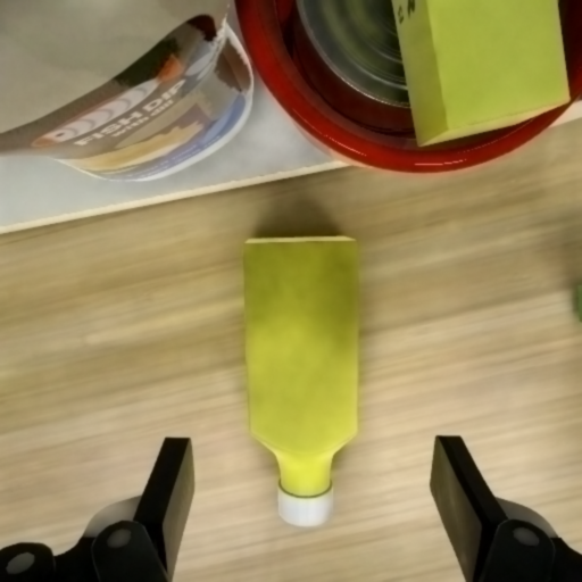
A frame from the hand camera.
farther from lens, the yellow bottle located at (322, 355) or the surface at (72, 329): The surface at (72, 329).
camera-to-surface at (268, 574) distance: 0.270 m.
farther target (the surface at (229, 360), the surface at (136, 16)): The surface at (229, 360).
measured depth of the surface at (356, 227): 0.241 m.
